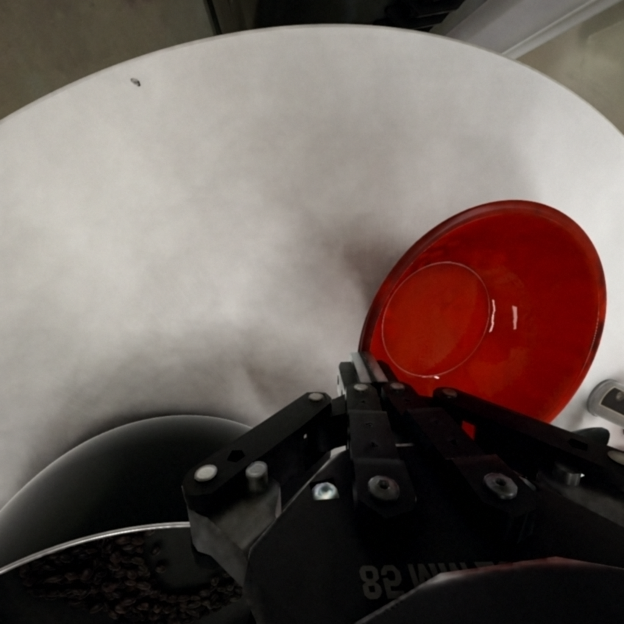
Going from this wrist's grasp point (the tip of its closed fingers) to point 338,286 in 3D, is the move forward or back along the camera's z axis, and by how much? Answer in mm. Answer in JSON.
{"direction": "forward", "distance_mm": 71}

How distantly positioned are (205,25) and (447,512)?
3.411ft

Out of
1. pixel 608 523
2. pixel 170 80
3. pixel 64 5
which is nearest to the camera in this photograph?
pixel 608 523

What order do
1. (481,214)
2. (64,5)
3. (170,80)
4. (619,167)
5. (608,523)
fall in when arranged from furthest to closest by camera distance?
(64,5)
(619,167)
(170,80)
(481,214)
(608,523)

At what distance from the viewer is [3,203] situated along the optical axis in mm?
178

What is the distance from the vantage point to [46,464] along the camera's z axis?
0.732 ft

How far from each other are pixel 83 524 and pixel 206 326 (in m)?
0.122

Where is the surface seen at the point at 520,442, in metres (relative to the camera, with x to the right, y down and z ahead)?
(0.064, 0.040, 0.098)

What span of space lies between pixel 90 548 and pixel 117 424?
10.2cm

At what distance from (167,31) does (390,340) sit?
937 millimetres

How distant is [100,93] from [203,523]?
217 mm

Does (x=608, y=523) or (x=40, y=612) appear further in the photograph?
(x=40, y=612)

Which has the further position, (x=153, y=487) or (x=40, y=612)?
(x=40, y=612)

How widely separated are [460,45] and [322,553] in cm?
29.3

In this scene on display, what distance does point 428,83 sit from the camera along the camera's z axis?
0.219 meters

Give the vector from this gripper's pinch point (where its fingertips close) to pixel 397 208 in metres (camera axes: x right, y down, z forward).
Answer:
(0.039, -0.107, 0.066)

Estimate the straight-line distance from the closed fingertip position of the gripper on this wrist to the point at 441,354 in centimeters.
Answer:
10.1

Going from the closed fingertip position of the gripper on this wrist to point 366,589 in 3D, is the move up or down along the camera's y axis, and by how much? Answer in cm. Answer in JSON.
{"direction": "down", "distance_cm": 2.0}

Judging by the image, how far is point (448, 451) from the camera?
0.083 meters

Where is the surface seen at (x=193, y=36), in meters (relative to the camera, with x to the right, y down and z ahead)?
(-0.282, -0.655, 0.760)

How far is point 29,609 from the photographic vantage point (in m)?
0.237

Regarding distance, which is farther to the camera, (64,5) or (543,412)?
(64,5)

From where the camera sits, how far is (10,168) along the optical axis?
0.175 m

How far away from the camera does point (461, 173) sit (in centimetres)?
24.3

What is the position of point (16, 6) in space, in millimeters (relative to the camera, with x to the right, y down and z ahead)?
(-621, -642, 671)

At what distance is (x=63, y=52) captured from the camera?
70.9cm

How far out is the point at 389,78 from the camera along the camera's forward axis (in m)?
0.211
